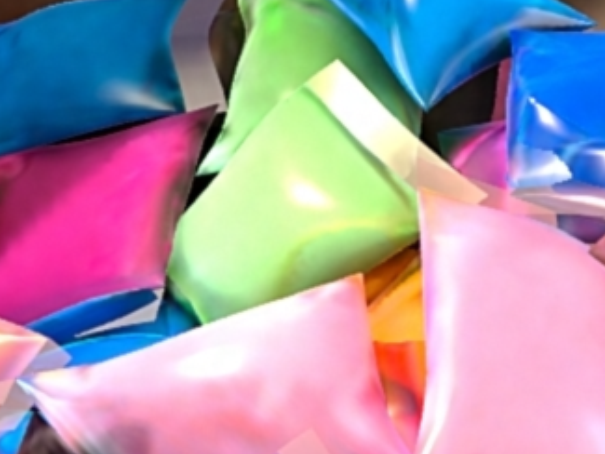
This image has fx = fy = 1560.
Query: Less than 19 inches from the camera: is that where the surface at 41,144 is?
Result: yes
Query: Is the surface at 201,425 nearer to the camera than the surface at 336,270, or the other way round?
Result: the surface at 201,425
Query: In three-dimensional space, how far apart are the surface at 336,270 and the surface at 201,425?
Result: 2.3 inches
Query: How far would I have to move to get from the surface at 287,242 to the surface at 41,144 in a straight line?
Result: 3.5 inches
